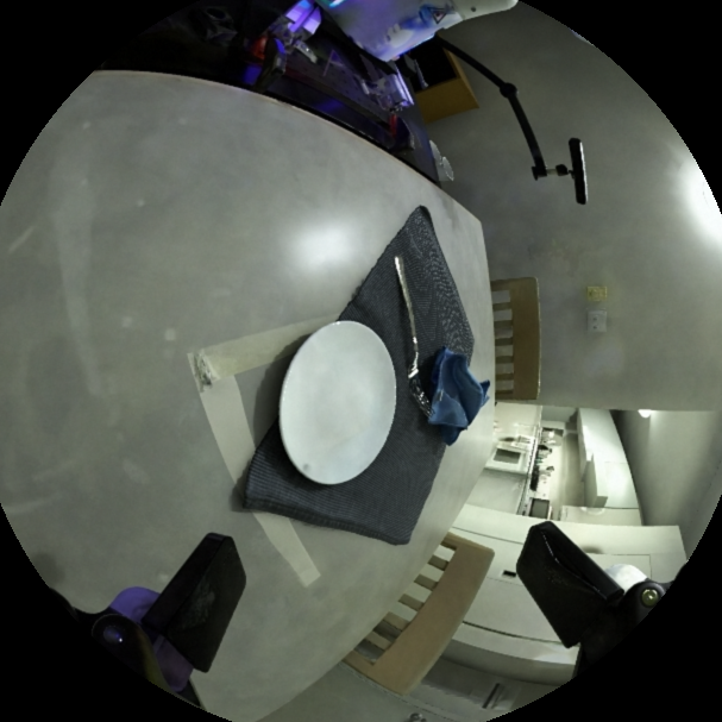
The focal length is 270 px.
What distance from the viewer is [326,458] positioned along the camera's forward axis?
20.8cm

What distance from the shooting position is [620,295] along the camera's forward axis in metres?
0.921

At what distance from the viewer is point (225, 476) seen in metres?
0.151

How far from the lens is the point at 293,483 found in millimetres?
190

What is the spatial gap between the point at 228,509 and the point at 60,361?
14.2cm

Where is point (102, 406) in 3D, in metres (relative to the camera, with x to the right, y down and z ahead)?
(-0.136, 0.025, 0.093)

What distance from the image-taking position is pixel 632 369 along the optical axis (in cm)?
94.1

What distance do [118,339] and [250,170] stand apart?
0.478 ft

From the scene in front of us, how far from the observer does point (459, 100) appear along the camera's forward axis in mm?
997

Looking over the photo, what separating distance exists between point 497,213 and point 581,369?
40.14 inches

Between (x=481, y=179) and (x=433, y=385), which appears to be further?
(x=481, y=179)

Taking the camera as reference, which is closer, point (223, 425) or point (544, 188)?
point (223, 425)

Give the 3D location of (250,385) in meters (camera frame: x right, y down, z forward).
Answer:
(-0.074, 0.017, 0.167)

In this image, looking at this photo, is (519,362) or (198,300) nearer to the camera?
(198,300)

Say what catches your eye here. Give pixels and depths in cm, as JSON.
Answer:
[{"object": "white plate", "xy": [326, 405], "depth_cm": 20.7}, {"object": "fork", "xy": [412, 375], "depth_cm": 32.3}, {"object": "wooden chair", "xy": [425, 628], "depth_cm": 34.8}, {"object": "blue cloth napkin", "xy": [463, 389], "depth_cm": 36.4}]

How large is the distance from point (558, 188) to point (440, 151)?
79.8 centimetres

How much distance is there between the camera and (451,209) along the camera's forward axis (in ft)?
1.500

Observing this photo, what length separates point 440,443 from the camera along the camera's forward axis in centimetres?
41.5
